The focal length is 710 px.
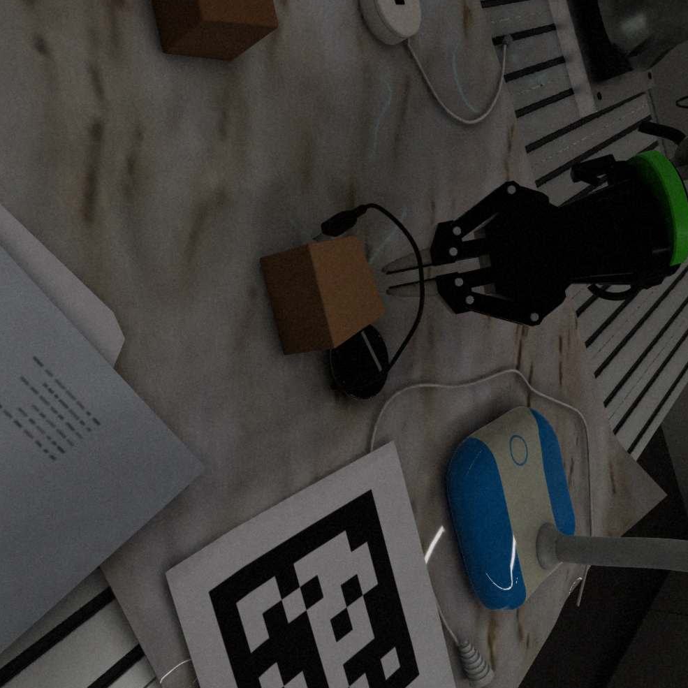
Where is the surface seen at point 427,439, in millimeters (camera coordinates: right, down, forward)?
(72, 82, 611)

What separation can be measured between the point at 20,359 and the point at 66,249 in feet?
0.24

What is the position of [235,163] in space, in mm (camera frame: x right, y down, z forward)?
(-75, -125, 493)

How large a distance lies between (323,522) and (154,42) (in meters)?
0.34

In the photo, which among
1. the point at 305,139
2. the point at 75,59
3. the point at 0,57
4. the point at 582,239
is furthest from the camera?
the point at 305,139

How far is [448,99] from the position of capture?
2.249ft

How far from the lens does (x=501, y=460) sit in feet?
2.04

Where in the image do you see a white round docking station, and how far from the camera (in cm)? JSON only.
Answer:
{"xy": [394, 4], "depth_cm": 60.3}

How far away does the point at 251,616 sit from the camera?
0.46m

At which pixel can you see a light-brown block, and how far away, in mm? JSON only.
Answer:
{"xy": [332, 290], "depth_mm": 471}

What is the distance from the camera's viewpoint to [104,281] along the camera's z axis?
0.41 meters

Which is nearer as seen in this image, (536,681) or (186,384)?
(186,384)

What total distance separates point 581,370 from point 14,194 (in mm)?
638

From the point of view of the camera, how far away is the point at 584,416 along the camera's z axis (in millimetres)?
815

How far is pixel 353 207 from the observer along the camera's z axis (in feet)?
1.88

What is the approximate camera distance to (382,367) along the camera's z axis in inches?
22.16

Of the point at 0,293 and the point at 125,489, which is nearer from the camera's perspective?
the point at 0,293

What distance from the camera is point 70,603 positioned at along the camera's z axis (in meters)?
0.39

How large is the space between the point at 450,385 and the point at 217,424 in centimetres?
24.6
